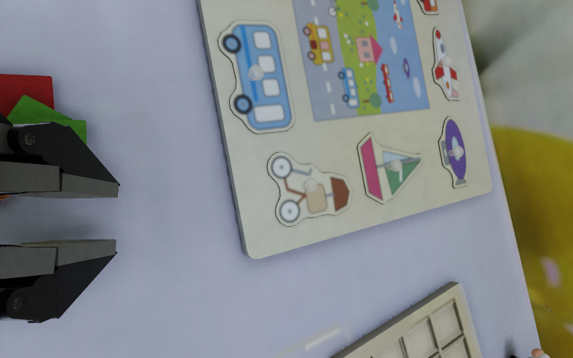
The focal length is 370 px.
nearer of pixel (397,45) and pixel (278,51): Pixel (278,51).
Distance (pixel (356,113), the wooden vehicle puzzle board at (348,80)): 0.024 m.
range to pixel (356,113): 0.256 m.
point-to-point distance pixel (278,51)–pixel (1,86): 0.146 m.
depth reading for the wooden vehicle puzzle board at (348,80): 0.256 m.
